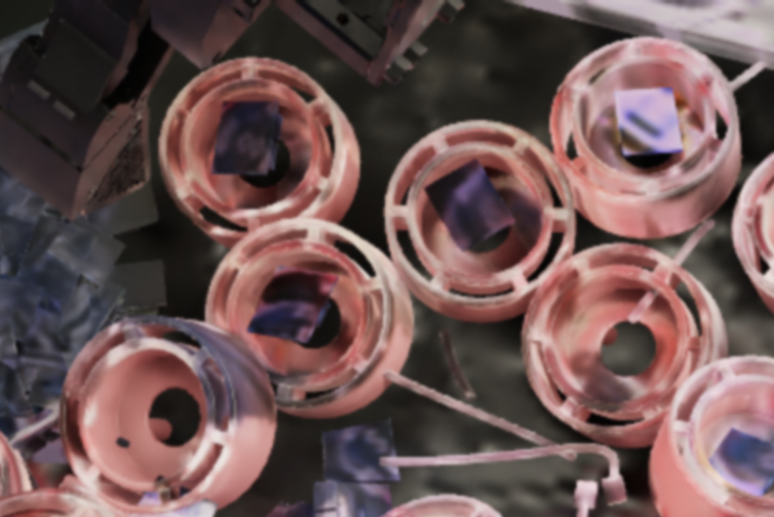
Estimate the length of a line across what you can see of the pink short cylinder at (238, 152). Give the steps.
Real span: about 5.8 cm
Endpoints: (160, 171), (351, 126)
Apparent span = sqrt((351 - 160)^2 + (171 - 126)^2) = 196 px
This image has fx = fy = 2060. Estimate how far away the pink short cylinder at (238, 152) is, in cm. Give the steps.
Distance from the camera = focal length * real span / apparent span = 2060 * 5.8 / 196 = 61.0 cm
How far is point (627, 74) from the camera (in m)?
0.619
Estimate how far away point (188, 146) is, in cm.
61.4
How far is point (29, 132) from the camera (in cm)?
47.8
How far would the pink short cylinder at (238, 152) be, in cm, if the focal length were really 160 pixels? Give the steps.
Distance from the camera = focal length * real span / apparent span = 160 * 5.8 / 196 = 4.7 cm
